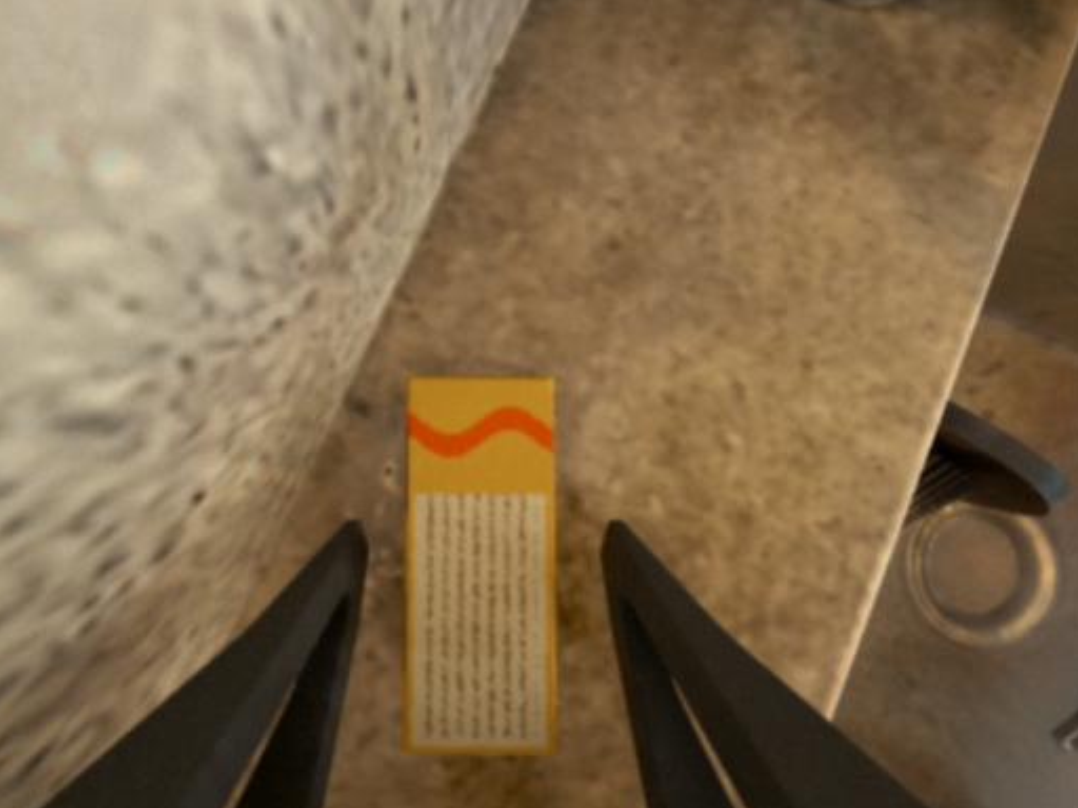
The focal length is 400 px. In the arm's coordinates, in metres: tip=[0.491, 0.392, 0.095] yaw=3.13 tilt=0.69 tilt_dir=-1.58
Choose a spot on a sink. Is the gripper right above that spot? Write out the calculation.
Sink: pixel (1074, 291)
Spot straight below the gripper: (484, 511)
Error right in the picture ≈ 0.334 m
Error up in the picture ≈ 0.102 m
Picture right, in the arm's axes = (cos(yaw), sin(yaw)) = (cos(3.13), sin(3.13)) = (-1.000, 0.012)
Picture up, in the arm's axes = (-sin(yaw), cos(yaw)) = (-0.012, -1.000)
Move = error right × picture right + error up × picture up = 0.334 × (-1.000, 0.012) + 0.102 × (-0.012, -1.000) = (-0.335, -0.098) m
New position = tip + move = (0.491, 0.392) + (-0.335, -0.098) = (0.156, 0.294) m
Length of the move = √((-0.335)² + (-0.098)²) = 0.349 m
Lined up (within 0.02 m)? 0.349 ≥ 0.02, so no
